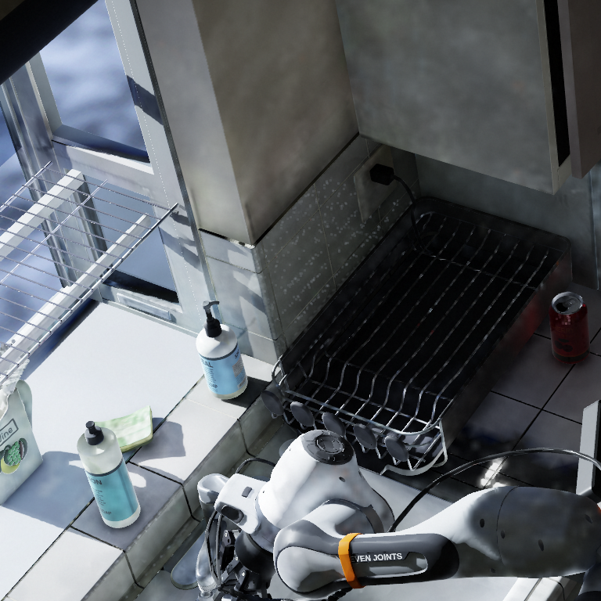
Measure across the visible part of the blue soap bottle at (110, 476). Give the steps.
Physical size: about 6.2 cm
Endpoints: (90, 484), (128, 471)
Size in pixels = sqrt((128 - 90)^2 + (484 - 471)^2) = 40 px
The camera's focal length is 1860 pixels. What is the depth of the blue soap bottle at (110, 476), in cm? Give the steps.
Distance from the camera = focal length * physical size / size in pixels = 1860 * 6.2 / 40 = 288.3 cm
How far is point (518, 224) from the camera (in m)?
3.304
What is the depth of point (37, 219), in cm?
302.8
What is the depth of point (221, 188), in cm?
292.2
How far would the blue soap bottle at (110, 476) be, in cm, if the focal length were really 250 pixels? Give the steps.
Distance from the camera = focal length * physical size / size in pixels = 250 * 6.2 / 40 = 38.8 cm
